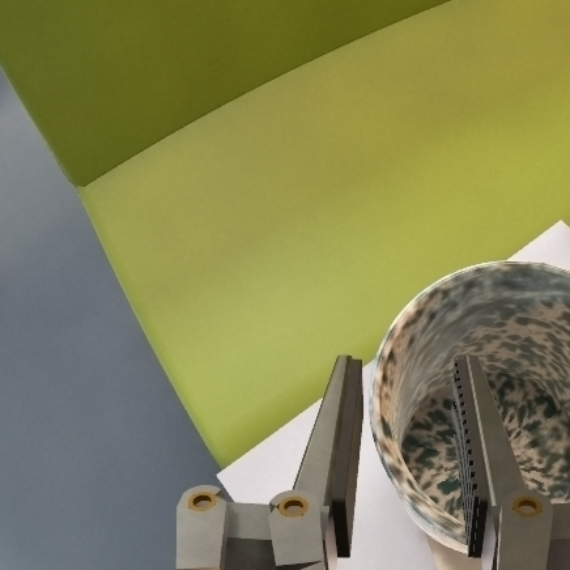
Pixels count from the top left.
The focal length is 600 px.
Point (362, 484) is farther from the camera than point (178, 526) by 12.8 cm.
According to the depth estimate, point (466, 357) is 17.3 cm from the camera.
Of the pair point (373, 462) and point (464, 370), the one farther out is point (373, 462).
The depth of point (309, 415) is 25.9 cm.
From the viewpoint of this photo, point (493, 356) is 22.8 cm away.
